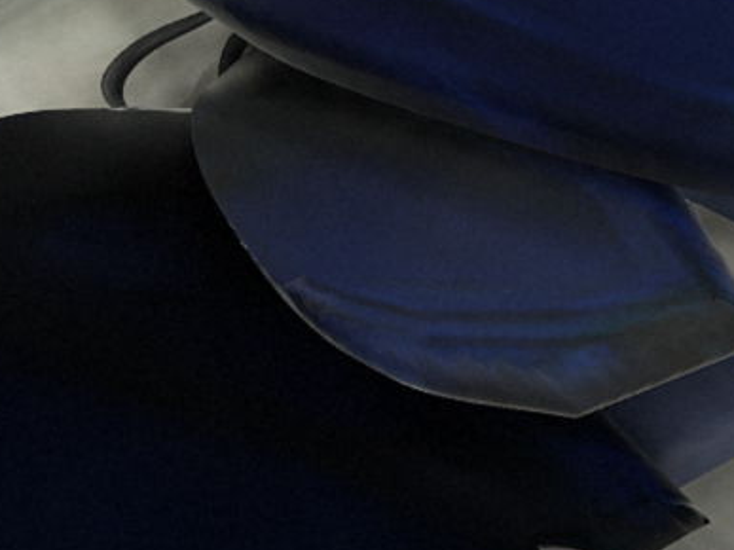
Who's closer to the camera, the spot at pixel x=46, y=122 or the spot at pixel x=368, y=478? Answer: The spot at pixel x=368, y=478
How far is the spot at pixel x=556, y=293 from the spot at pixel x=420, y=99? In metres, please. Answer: 0.035 metres
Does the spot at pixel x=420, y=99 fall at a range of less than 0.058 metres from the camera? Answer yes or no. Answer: No
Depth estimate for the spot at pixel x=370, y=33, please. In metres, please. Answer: 0.083 metres
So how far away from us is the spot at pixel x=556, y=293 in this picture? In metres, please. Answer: 0.074 metres
